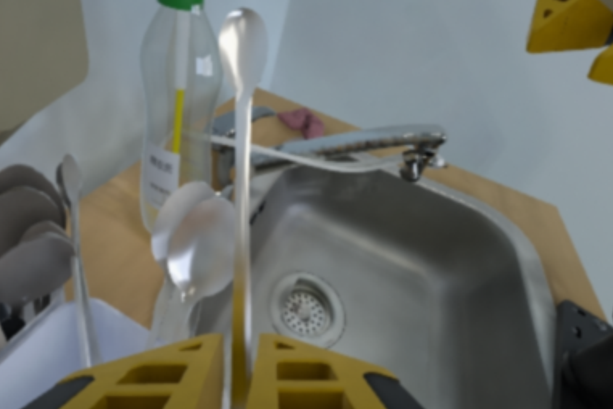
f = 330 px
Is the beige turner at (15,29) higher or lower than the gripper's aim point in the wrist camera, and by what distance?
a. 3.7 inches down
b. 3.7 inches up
b. 3.7 inches up
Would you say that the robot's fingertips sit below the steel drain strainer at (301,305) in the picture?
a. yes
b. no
a. yes
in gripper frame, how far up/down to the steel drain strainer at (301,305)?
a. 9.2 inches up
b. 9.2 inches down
b. 9.2 inches down
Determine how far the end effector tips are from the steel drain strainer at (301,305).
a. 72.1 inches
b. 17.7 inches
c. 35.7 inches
b. 17.7 inches
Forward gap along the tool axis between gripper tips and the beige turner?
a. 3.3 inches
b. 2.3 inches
b. 2.3 inches
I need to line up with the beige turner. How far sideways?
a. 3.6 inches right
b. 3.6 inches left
b. 3.6 inches left
